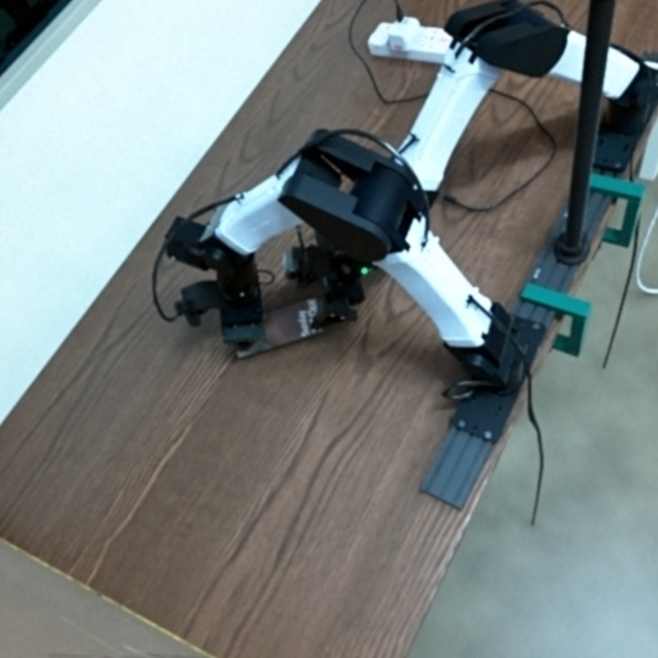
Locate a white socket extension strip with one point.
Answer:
(409, 45)

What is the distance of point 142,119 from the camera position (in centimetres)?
118.1

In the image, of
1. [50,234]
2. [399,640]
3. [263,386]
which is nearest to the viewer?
[399,640]

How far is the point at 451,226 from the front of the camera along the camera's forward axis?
107.3 centimetres

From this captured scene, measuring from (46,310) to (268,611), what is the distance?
0.686m

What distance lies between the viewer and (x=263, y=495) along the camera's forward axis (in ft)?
3.033

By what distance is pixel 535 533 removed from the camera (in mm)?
1481

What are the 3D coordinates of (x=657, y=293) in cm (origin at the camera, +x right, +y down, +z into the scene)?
(91.5, -9.8, 169.4)

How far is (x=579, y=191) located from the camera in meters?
0.820

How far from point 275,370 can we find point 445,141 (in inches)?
18.02

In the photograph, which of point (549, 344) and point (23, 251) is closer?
point (549, 344)

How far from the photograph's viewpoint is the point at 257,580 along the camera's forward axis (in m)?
0.865

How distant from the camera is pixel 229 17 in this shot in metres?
1.281

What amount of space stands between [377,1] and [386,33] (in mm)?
182

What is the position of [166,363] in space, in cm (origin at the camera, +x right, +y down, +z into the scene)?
(-29.5, 6.2, 109.7)

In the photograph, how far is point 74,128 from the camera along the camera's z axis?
1.066 m

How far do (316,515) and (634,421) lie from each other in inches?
40.73

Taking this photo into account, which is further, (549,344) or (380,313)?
(380,313)
